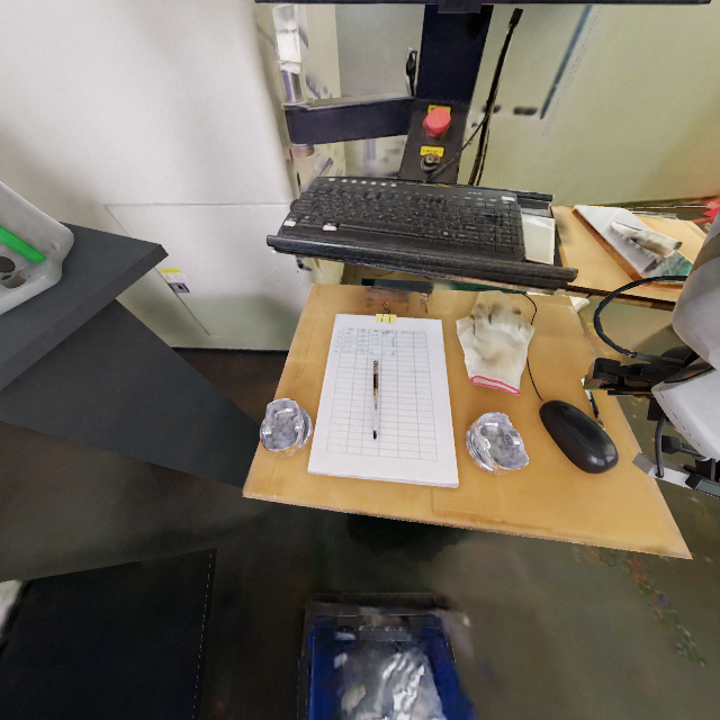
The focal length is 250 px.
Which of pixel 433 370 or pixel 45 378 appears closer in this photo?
pixel 45 378

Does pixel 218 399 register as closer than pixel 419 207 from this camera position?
No

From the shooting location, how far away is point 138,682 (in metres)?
0.423

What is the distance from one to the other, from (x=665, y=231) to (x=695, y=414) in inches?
12.39

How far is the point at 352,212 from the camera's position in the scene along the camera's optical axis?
0.360 metres

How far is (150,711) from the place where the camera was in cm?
43.3

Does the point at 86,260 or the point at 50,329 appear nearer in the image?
the point at 50,329

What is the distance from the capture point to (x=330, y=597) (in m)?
0.710

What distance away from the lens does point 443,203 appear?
0.361m

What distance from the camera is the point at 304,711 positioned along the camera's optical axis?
23.67 inches

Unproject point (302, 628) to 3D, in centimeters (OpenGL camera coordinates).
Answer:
(-15.6, -72.4, -67.9)

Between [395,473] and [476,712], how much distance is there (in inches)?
16.67

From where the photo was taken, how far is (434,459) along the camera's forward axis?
362 millimetres

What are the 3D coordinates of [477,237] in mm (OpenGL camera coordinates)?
(150, 156, -322)

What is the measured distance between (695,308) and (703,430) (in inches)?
4.69

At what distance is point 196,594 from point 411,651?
0.510 m

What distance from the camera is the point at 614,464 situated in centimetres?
33.7
